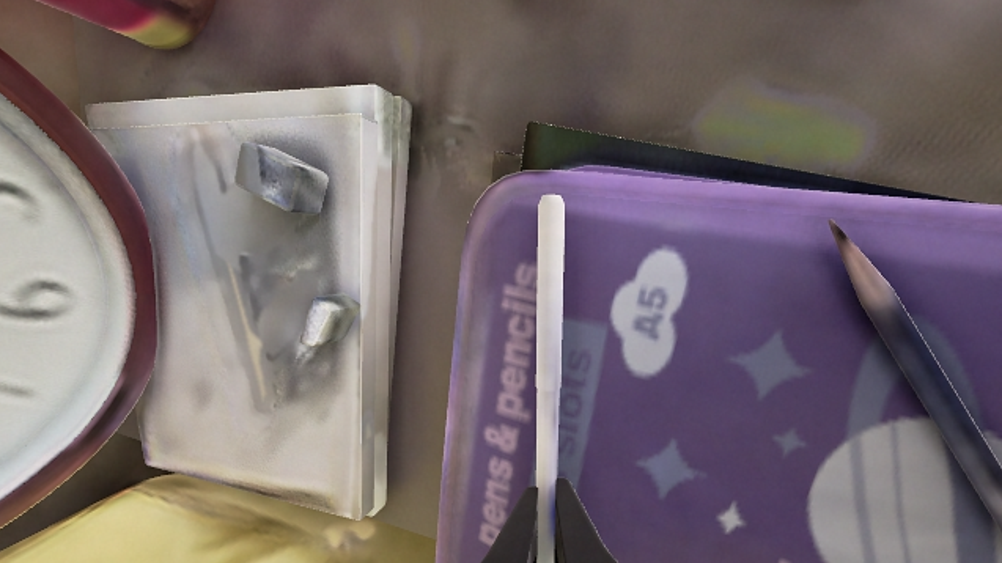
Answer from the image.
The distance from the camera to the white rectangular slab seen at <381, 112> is 19.2 cm.
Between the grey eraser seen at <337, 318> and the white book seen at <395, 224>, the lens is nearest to the grey eraser.
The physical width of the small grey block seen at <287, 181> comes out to 2.3 cm.
